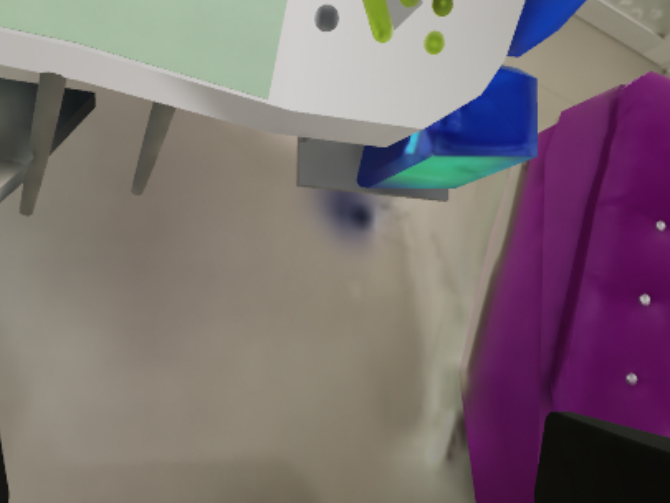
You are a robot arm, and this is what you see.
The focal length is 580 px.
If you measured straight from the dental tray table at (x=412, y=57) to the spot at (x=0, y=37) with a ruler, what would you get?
19.8 cm
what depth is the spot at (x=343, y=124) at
31.9 cm
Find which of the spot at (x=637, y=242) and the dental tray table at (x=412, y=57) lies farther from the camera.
The spot at (x=637, y=242)
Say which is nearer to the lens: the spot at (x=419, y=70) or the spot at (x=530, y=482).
The spot at (x=419, y=70)
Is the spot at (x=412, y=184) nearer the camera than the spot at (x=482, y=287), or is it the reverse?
The spot at (x=412, y=184)
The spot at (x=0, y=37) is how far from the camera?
24.7 cm
